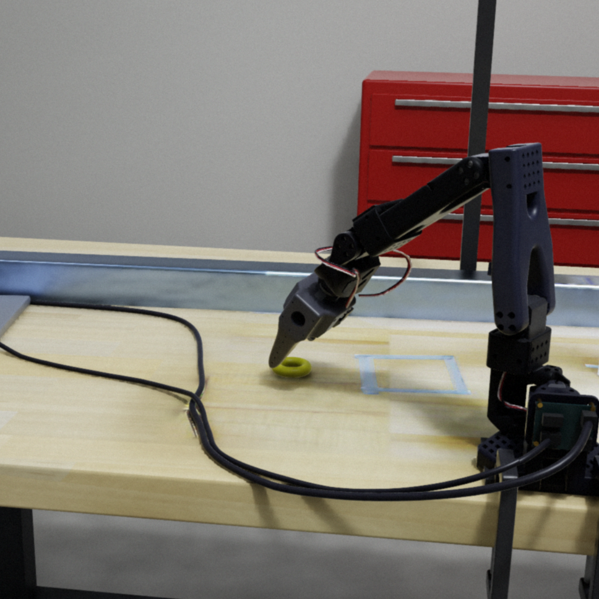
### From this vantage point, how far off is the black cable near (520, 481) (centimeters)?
66.3 centimeters

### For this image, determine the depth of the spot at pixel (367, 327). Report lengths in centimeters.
113.7 centimeters

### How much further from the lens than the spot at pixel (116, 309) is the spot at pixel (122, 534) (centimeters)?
107.4 centimeters

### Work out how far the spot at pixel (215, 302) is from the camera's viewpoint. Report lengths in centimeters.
118.1 centimeters

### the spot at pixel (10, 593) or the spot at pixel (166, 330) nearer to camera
the spot at pixel (166, 330)

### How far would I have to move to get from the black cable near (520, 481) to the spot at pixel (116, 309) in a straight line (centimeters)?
63.0 centimeters

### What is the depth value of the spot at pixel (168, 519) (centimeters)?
77.9 centimeters

